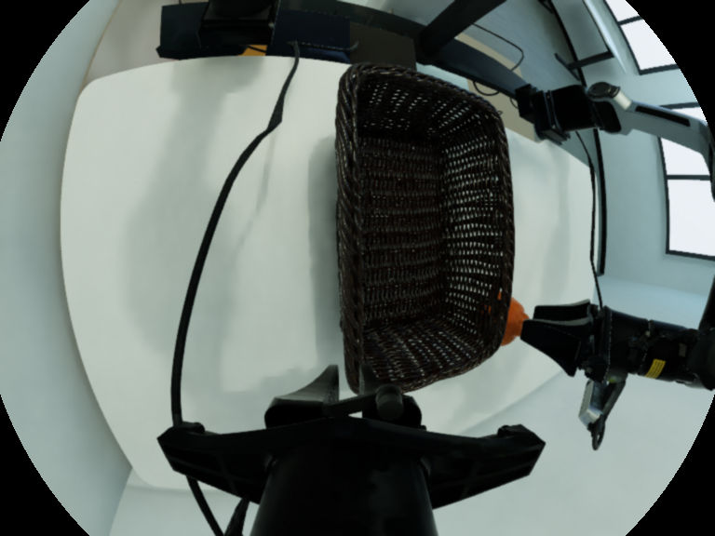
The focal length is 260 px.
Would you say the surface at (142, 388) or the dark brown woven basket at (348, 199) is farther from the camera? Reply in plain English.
The surface at (142, 388) is more distant.
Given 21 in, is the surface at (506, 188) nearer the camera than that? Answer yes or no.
Yes
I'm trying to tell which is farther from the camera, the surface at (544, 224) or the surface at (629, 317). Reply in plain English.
The surface at (544, 224) is the farther one.
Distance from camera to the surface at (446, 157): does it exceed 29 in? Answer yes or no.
No
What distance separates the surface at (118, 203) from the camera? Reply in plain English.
I'd say 7.6 in.
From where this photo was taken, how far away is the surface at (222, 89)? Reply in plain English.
It's about 8.5 in away.
